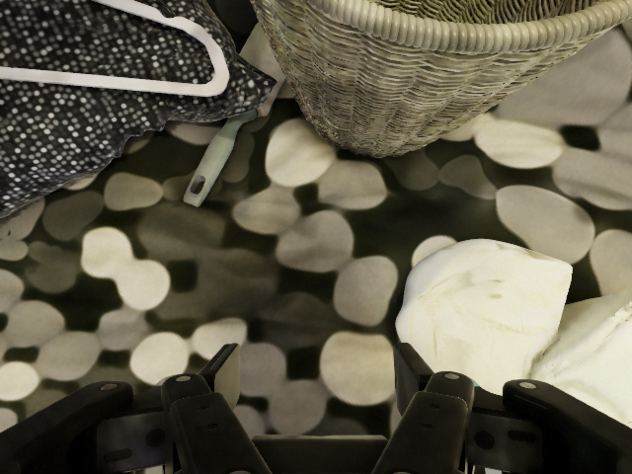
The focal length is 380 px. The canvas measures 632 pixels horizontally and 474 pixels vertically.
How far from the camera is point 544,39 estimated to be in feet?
0.566

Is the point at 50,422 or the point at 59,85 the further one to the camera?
the point at 59,85

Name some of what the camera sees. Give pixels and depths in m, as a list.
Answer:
- white clothes hanger (213, 50): 0.340 m

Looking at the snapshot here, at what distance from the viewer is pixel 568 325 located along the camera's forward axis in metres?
0.315

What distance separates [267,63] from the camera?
428mm

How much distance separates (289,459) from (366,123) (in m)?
0.271

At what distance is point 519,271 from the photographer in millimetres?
333

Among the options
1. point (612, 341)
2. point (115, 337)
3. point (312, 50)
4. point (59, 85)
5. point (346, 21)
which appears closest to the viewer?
point (346, 21)

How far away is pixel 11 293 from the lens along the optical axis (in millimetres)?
389

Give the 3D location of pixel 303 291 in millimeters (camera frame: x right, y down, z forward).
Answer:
(-12, 54, 378)

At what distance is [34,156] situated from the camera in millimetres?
339

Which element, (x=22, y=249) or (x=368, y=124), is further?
(x=22, y=249)

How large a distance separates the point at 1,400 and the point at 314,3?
444mm

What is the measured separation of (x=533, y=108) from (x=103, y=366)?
20.93 inches

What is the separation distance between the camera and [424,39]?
0.174m

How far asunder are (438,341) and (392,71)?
21.6 cm

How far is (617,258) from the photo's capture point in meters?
0.380

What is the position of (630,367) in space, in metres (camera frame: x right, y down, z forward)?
(0.219, 0.091, 0.264)
